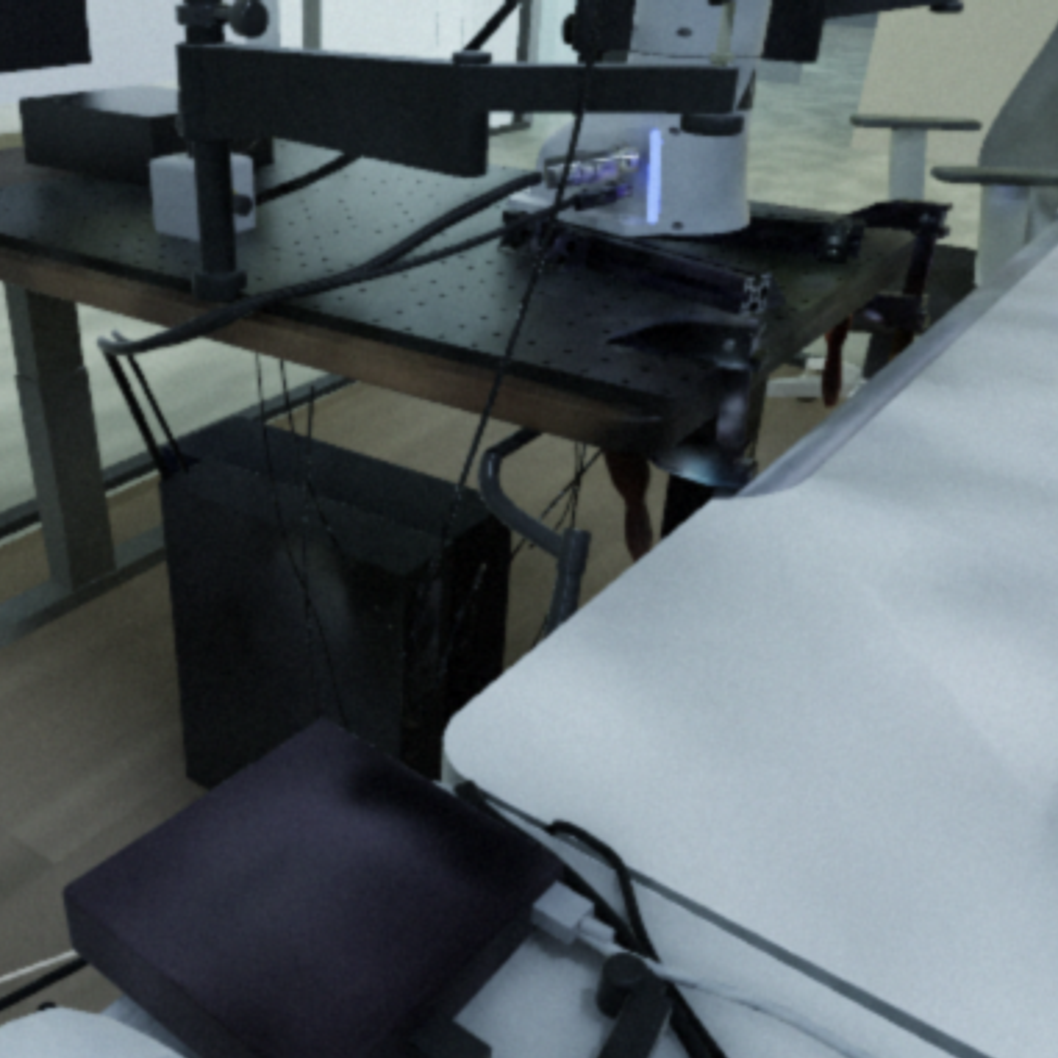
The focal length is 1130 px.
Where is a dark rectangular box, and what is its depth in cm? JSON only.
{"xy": [290, 951], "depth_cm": 35.2}
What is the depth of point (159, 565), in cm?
201.5
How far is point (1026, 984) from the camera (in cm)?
38.0
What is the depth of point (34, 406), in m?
1.67
